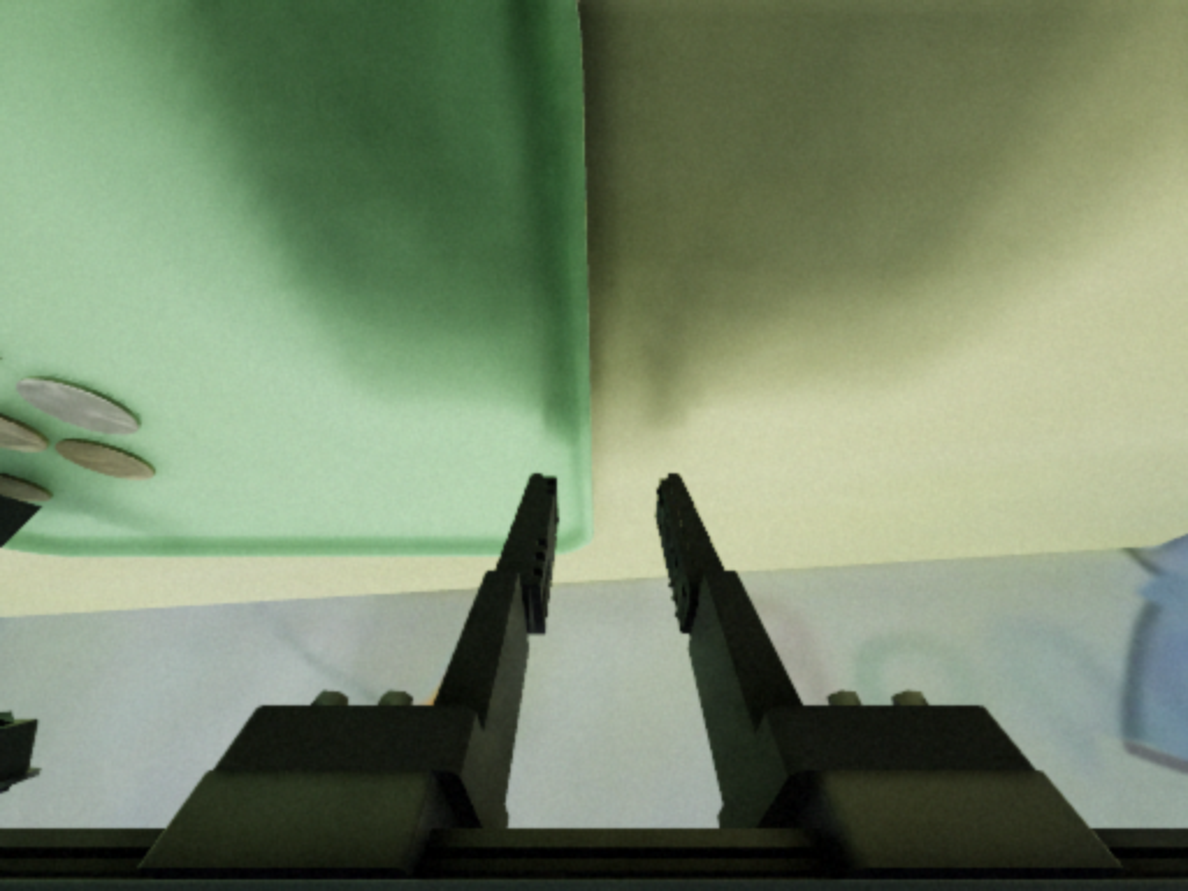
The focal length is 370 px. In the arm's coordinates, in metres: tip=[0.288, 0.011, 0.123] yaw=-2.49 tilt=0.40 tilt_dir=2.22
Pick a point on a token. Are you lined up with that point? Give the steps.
Token: pixel (19, 435)
Going straight down, the gripper lands at: (603, 426)
Gap right in the picture ≈ -0.186 m
Gap up in the picture ≈ 0.002 m
Picture right, in the arm's axes = (cos(yaw), sin(yaw)) = (cos(-2.49), sin(-2.49)) = (-0.795, -0.606)
Picture up, in the arm's axes = (-sin(yaw), cos(yaw)) = (0.606, -0.795)
Move = gap right · picture right + gap up · picture up = -0.186 · (-0.795, -0.606) + 0.002 · (0.606, -0.795) = (0.149, 0.111) m
Target = tip + move = (0.288, 0.011) + (0.149, 0.111) = (0.437, 0.122) m
Distance to move = √(0.149² + 0.111²) = 0.186 m
Lined up (within 0.02 m)? 0.186 ≥ 0.02, so no
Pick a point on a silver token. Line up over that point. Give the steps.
Silver token: pixel (61, 397)
Going straight down, the gripper lands at: (603, 426)
Gap right in the picture ≈ -0.153 m
Gap up in the picture ≈ 0.019 m
Picture right, in the arm's axes = (cos(yaw), sin(yaw)) = (cos(-2.49), sin(-2.49)) = (-0.795, -0.606)
Picture up, in the arm's axes = (-sin(yaw), cos(yaw)) = (0.606, -0.795)
Move = gap right · picture right + gap up · picture up = -0.153 · (-0.795, -0.606) + 0.019 · (0.606, -0.795) = (0.133, 0.078) m
Target = tip + move = (0.288, 0.011) + (0.133, 0.078) = (0.421, 0.089) m
Distance to move = √(0.133² + 0.078²) = 0.154 m
Already lined up (within 0.02 m)? 0.154 ≥ 0.02, so no
